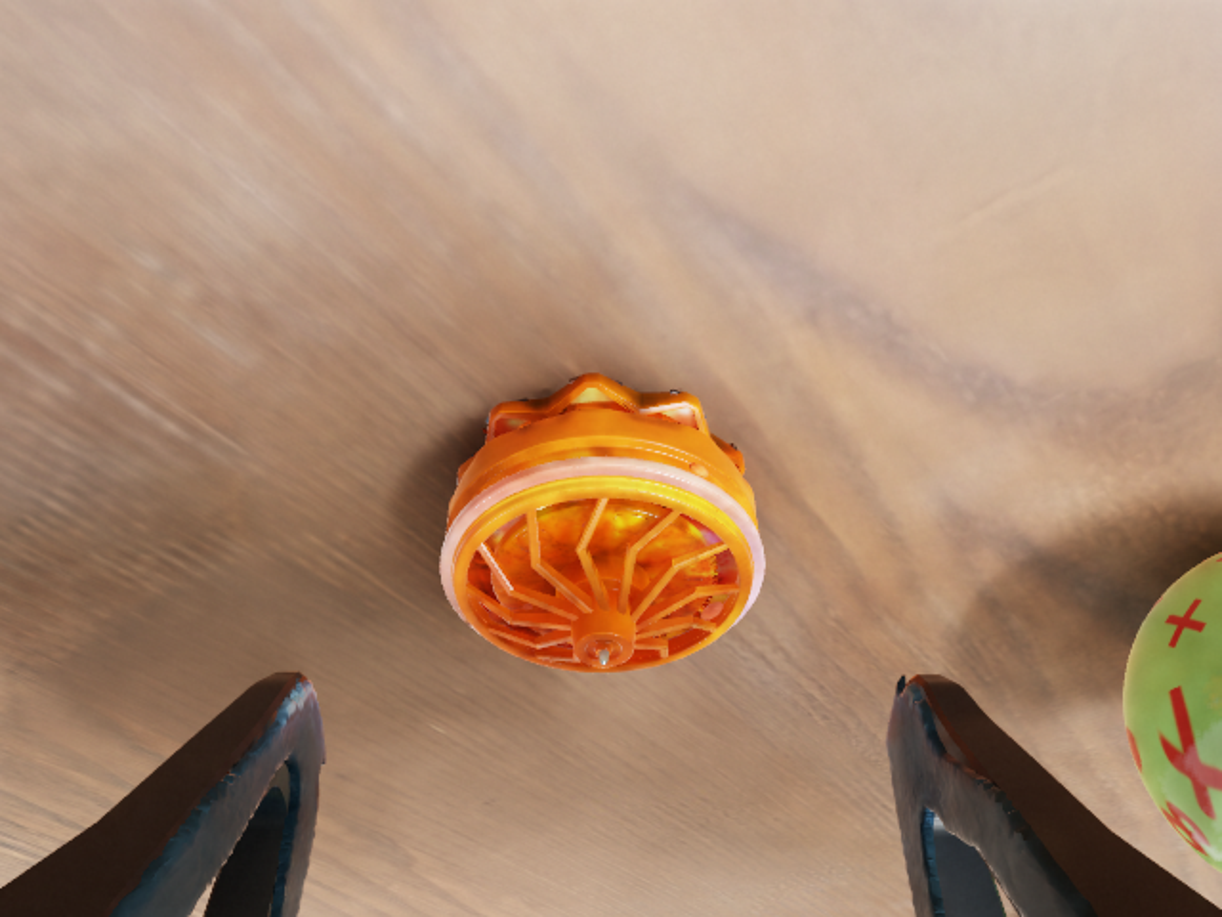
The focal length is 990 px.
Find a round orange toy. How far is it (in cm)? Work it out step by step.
Location: (665, 511)
Edge pixels: (454, 494), (765, 561)
Apparent size = √((765 − 454)² + (561 − 494)²) = 318 px
Physical size ≈ 5.0 cm
Depth = focal length × physical size ÷ apparent size = 990 × 5.0 ÷ 318 = 15.6 cm
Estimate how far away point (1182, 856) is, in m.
0.289
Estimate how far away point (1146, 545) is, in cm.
18.9
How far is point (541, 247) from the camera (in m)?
0.141
